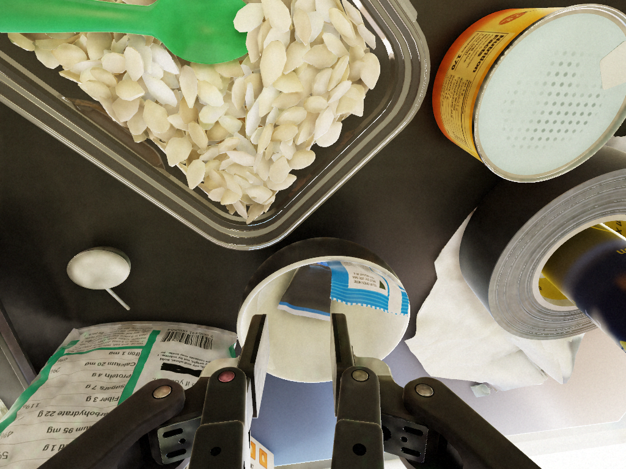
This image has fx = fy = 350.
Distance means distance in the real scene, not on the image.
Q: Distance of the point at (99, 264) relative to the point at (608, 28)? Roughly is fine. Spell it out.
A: twelve inches
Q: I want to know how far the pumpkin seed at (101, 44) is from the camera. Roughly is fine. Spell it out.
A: six inches
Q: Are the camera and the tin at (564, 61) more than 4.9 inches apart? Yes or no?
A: yes
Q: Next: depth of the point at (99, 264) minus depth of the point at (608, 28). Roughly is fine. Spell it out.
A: three inches
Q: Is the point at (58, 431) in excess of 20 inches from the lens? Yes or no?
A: no
